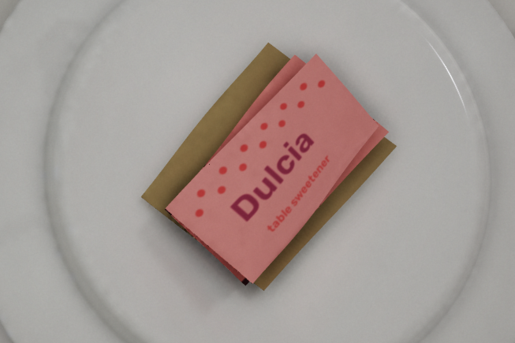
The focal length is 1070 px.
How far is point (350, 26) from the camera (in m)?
0.332
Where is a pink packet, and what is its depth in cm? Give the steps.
Location: (315, 132)
Edge pixels: (209, 246), (349, 91)
Span in pixels = sqrt((349 - 209)**2 + (246 - 91)**2) = 209 px
Physical span ~ 6.2 cm
Depth = focal length * physical span / span in pixels = 1070 * 6.2 / 209 = 31.7 cm
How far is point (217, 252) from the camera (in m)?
0.300
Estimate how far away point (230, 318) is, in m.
0.313
